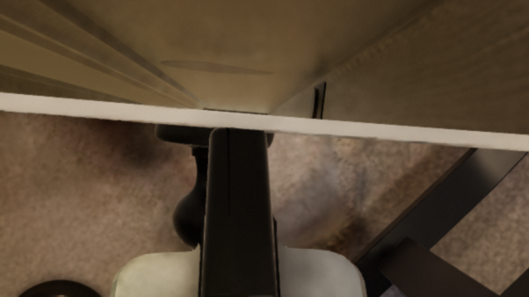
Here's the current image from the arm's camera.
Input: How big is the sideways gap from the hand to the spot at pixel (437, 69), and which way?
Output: right 4.4 centimetres
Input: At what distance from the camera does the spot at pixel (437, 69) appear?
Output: 15.6 centimetres
